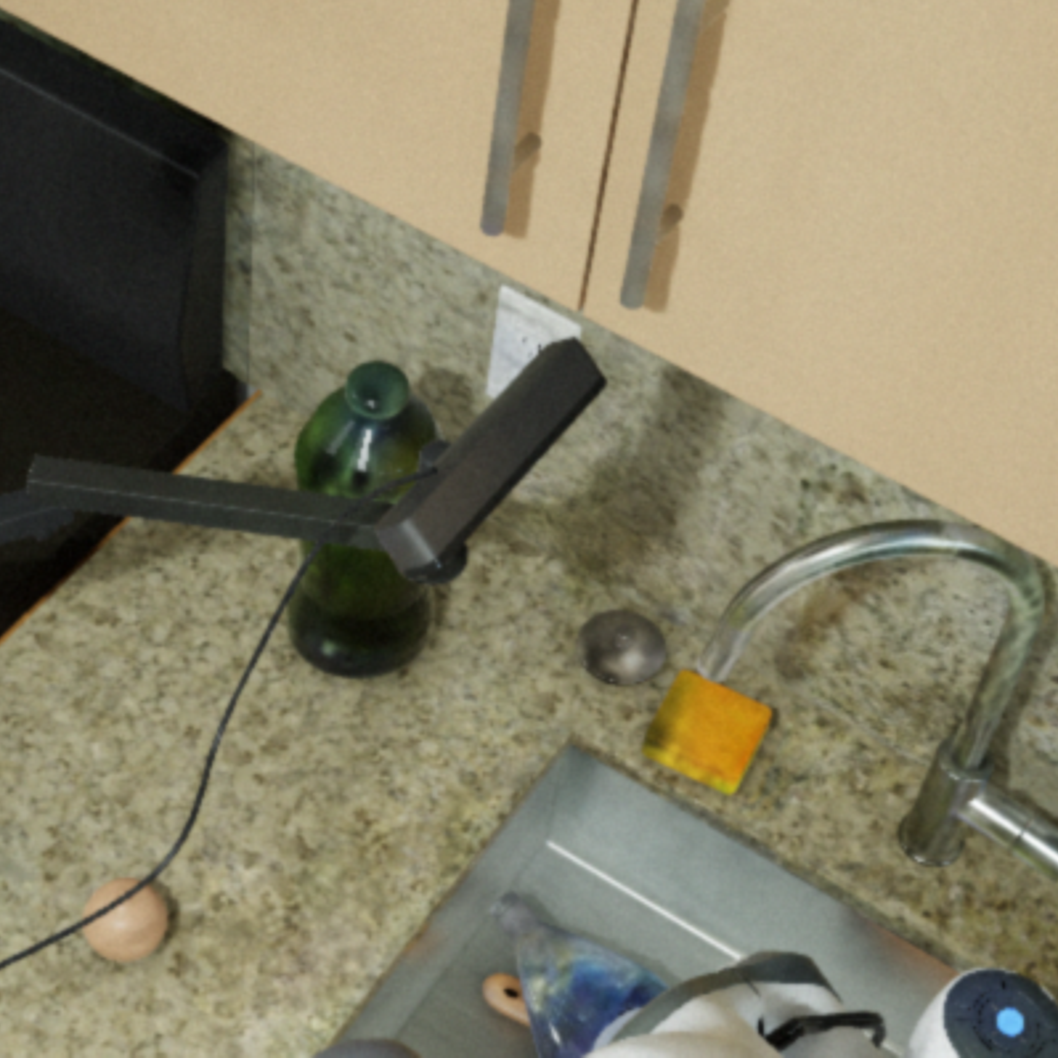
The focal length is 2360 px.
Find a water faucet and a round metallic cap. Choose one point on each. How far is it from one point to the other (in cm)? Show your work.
Water faucet: pixel (1006, 820), depth ~ 163.9 cm
Round metallic cap: pixel (608, 653), depth ~ 178.7 cm
Difference across the image ~ 28.8 cm
Depth difference = 178.7 - 163.9 = 14.8 cm
Straight-line distance = sqrt(difference across the image**2 + depth difference**2) = sqrt(28.8**2 + 14.8**2) = 32.4 cm
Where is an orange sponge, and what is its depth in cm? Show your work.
Location: (719, 719)
Opposite edges: (657, 708), (755, 754)
Span in pixels = sqrt((755 - 657)**2 + (754 - 708)**2) = 108 px
Actual span ~ 7.8 cm
Depth = focal length * actual span / span in pixels = 2360 * 7.8 / 108 = 170.4 cm
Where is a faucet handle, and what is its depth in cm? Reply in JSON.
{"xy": [1051, 855], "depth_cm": 162.6}
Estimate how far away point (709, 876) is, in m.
1.773
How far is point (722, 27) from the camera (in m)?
1.037
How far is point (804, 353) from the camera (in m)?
1.131
